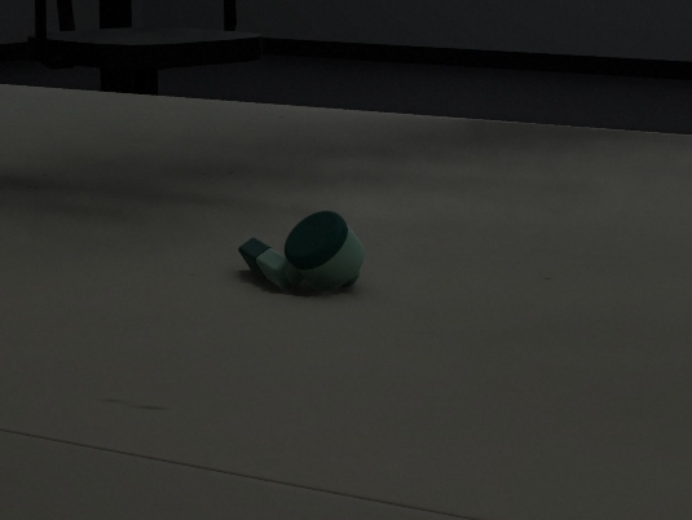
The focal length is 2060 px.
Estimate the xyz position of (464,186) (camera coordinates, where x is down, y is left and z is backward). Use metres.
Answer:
(-0.020, -0.032, -0.557)

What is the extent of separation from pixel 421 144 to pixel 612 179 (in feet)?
0.294

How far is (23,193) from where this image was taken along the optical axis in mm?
542

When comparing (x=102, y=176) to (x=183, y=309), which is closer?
(x=183, y=309)

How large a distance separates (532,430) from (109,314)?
0.109 m

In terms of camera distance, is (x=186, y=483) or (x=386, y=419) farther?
(x=386, y=419)

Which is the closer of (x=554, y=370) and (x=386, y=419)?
(x=386, y=419)

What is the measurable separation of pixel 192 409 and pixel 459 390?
4.5 cm

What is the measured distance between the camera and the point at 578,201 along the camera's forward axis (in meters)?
0.534

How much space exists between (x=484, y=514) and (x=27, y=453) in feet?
0.227

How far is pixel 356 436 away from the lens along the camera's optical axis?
30.8 centimetres

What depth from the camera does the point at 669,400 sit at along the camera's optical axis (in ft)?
1.086

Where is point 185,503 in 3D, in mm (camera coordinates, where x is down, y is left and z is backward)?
(32, 21, -273)

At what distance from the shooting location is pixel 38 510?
0.270m

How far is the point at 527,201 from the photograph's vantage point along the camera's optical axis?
0.533 meters

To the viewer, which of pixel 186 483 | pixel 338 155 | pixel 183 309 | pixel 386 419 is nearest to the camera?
pixel 186 483

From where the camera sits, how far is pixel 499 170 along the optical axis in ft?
1.934

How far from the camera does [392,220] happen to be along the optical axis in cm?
50.2

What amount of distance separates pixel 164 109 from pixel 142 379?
0.404 m

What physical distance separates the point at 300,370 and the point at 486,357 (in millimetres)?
34

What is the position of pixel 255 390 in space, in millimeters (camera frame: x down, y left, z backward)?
(21, 15, -336)

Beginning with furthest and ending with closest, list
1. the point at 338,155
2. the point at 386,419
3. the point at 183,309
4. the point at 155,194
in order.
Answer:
1. the point at 338,155
2. the point at 155,194
3. the point at 183,309
4. the point at 386,419

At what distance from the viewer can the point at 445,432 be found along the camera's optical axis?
0.311 meters
